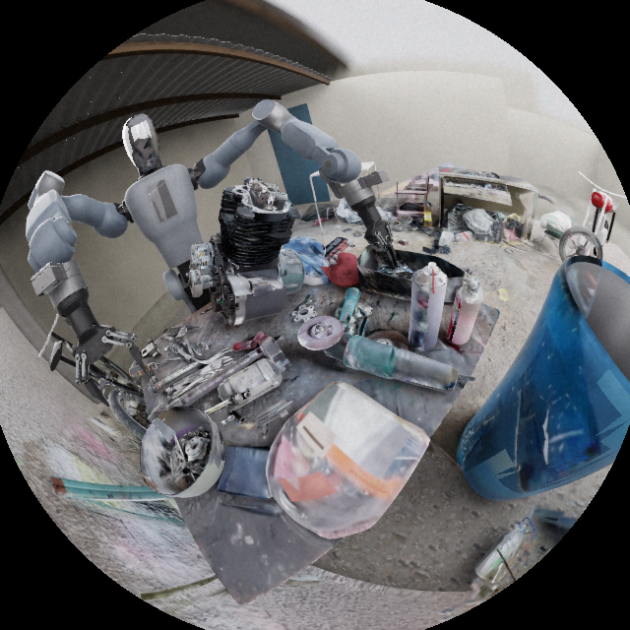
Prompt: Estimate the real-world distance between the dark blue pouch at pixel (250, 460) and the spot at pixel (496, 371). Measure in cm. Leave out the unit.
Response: 141.8

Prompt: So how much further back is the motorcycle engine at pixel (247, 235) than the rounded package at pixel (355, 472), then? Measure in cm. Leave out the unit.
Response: 15.7

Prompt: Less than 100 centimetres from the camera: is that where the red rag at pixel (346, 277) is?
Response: yes

